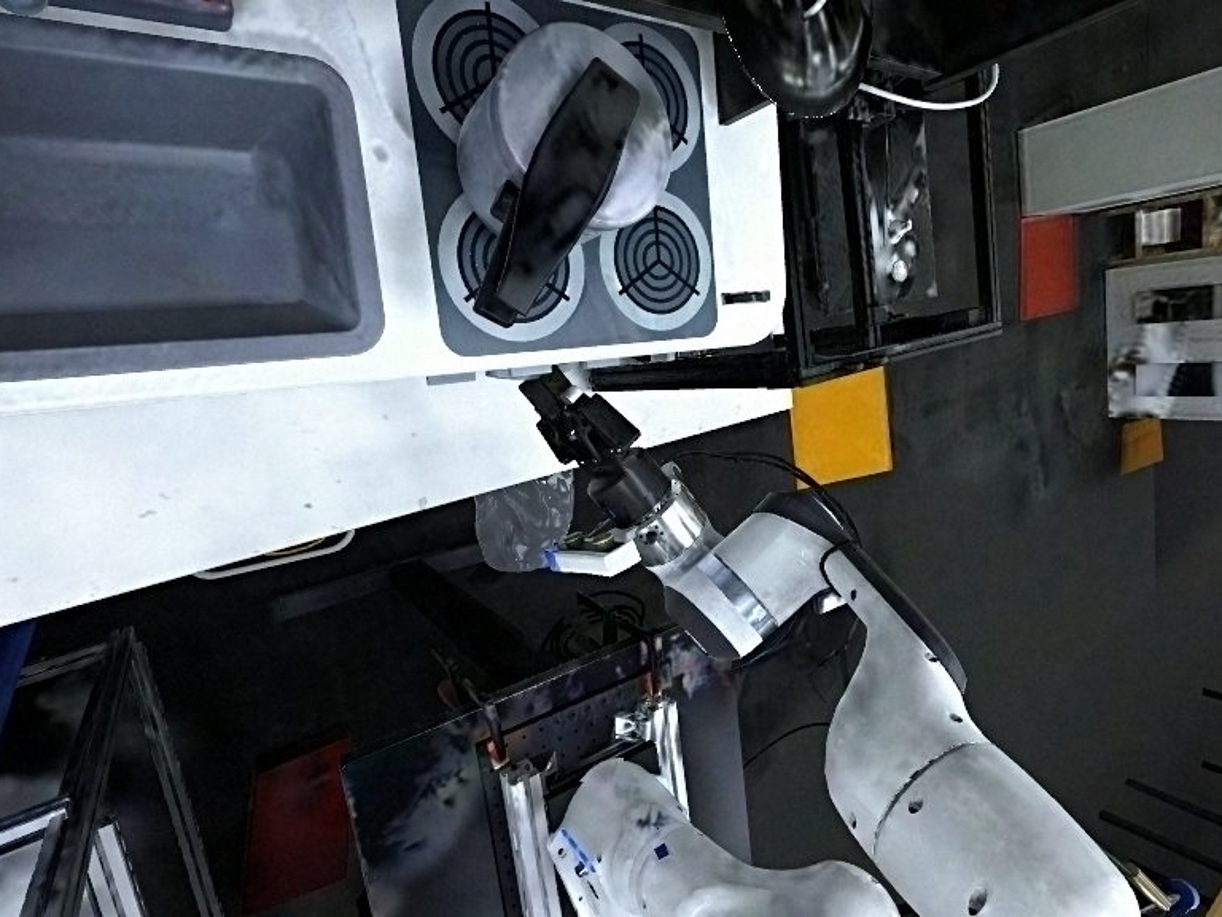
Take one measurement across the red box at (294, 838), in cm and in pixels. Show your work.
Real span ≈ 38.0 cm
Endpoints: (292, 899), (298, 740)
Span in pixels = sqrt((298 - 292)^2 + (899 - 740)^2) = 159 px
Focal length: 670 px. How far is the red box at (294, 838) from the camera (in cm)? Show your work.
Distance = focal length * real span / span in pixels = 670 * 38.0 / 159 = 160.1 cm
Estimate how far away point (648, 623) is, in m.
2.301
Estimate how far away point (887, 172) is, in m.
0.842
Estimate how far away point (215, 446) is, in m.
0.846
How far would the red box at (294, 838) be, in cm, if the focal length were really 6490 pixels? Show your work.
Distance = focal length * real span / span in pixels = 6490 * 38.0 / 159 = 1551.1 cm
